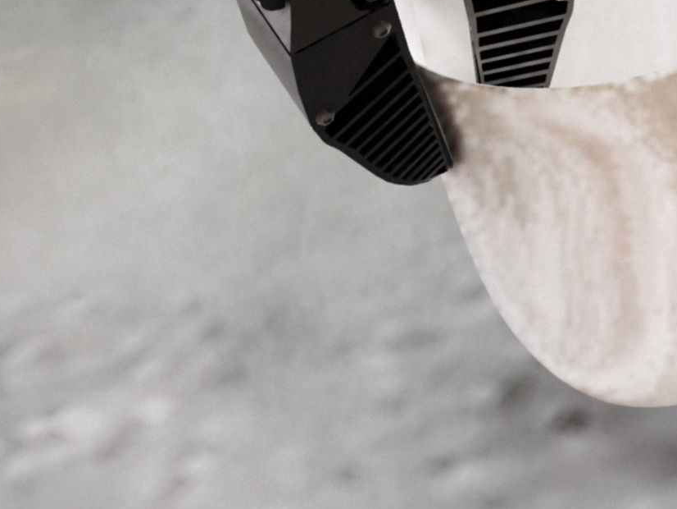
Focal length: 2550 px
### Measure the straight-line distance from pixel (670, 47) to pixel (427, 152). Give it in mm.
approximately 88 millimetres

### Tell me the distance from the viewpoint to pixel (575, 43). Give it in mm.
approximately 573 millimetres

### Give me the depth of pixel (670, 47). Give it in mm.
approximately 571 millimetres

### Find the depth of pixel (656, 346). Give it in mm.
approximately 528 millimetres

### Give the depth of pixel (611, 124) relative to the camera. Give it in mm.
approximately 490 millimetres

### Work out how far pixel (501, 33) is from the camera's viewpoint. Give it in mm.
approximately 495 millimetres

### Has pixel (622, 176) got more than 900 millimetres of space between it and the camera? True or false?
false

### Distance of pixel (427, 152) from the lens (mm)?
approximately 509 millimetres

